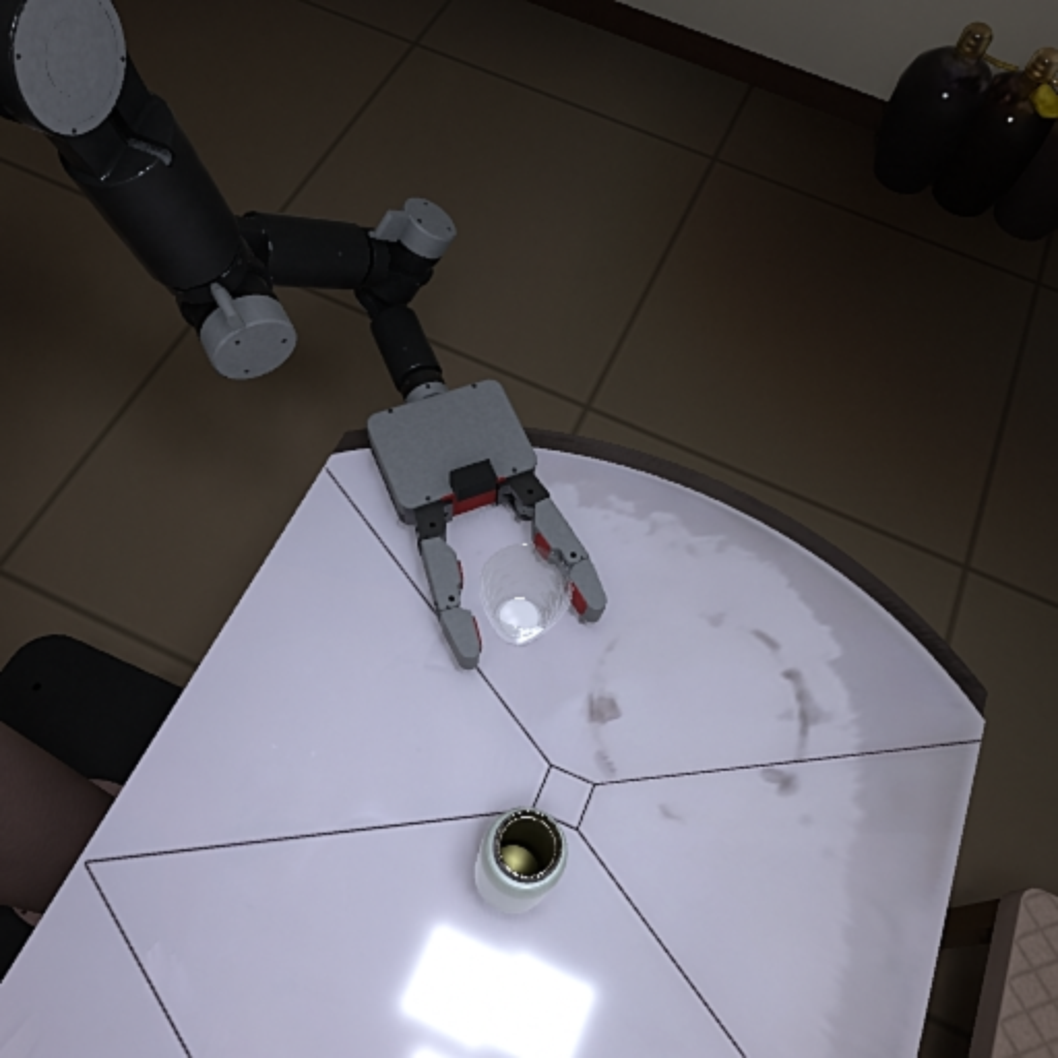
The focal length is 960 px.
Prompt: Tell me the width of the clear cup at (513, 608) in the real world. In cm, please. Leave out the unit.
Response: 8.8

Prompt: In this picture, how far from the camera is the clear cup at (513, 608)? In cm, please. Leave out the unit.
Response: 93.6

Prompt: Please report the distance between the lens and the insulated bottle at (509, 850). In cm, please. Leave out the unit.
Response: 83.6

